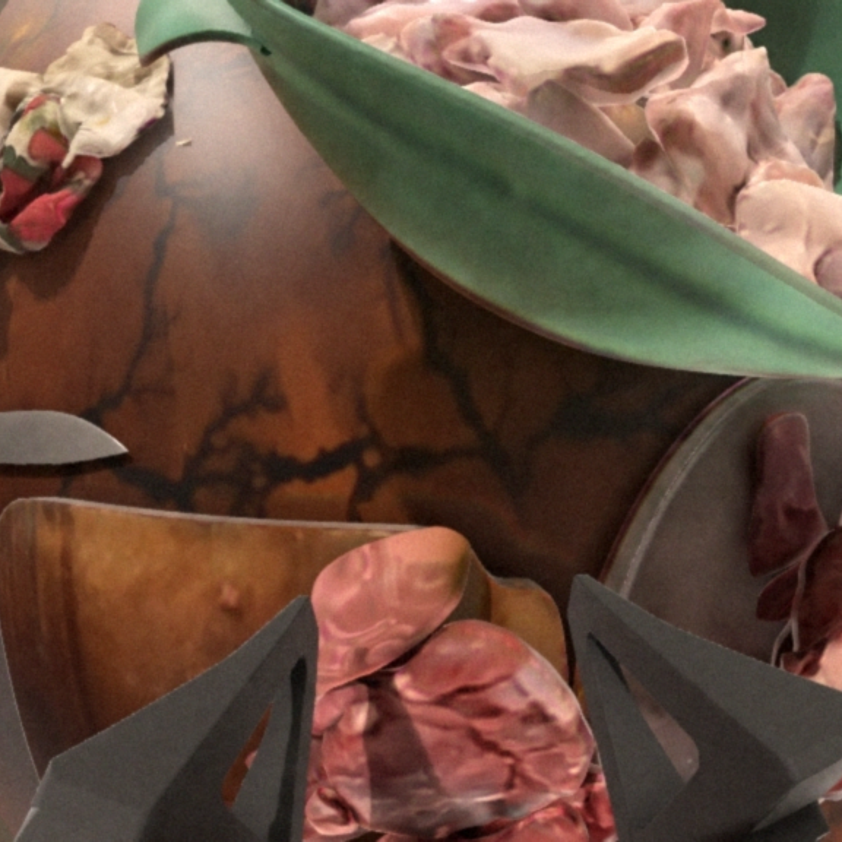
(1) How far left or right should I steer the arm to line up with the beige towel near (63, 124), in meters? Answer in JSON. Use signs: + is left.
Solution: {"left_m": 0.195}
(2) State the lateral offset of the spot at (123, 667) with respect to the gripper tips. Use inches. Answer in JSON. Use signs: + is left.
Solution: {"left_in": 5.0}
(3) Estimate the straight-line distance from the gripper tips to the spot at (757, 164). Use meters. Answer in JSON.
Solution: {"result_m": 0.166}
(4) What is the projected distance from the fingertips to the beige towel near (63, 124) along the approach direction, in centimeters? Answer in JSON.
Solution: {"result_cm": 12.8}
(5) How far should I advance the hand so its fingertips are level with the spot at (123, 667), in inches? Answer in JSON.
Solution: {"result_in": 0.5}
